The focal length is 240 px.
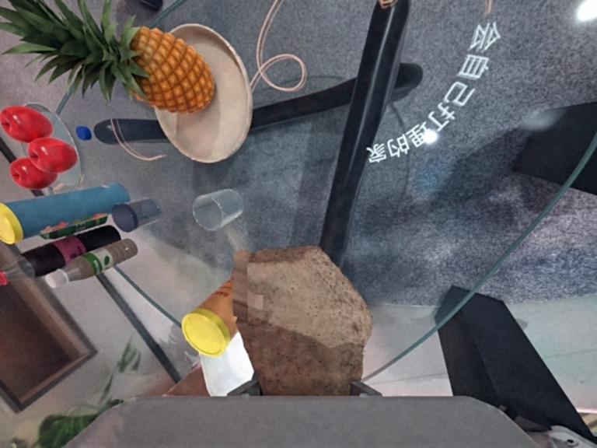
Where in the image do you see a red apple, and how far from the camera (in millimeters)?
(15, 122), 498 millimeters

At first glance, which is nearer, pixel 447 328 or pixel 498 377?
pixel 498 377

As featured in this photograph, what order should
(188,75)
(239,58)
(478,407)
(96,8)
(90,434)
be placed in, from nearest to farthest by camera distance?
(90,434) < (478,407) < (188,75) < (239,58) < (96,8)

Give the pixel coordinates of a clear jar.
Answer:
[123,218]

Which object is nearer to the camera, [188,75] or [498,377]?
[188,75]

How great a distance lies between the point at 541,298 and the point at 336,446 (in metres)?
0.89

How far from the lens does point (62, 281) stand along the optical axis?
474 millimetres

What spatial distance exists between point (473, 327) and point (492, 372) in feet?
0.42

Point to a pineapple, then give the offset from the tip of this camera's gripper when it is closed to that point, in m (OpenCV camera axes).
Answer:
(153,68), offset (-0.184, -0.310, 0.119)

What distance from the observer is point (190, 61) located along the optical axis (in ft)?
1.09

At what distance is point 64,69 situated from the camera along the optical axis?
0.872ft

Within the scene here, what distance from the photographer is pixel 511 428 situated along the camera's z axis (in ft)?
0.36

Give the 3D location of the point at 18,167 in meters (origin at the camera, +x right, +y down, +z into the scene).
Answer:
(-0.632, -0.127, 0.545)

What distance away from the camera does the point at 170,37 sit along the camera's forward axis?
0.32 m

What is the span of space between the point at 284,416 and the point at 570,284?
90.8 centimetres

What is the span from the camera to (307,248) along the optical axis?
16.8 centimetres

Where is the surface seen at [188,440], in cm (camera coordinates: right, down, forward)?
(-4.7, 9.2, 10.3)

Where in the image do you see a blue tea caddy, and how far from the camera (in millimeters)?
[98, 202], 498 millimeters

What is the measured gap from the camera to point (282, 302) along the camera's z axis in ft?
0.47

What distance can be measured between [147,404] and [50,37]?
33.1 centimetres

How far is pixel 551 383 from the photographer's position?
477 mm
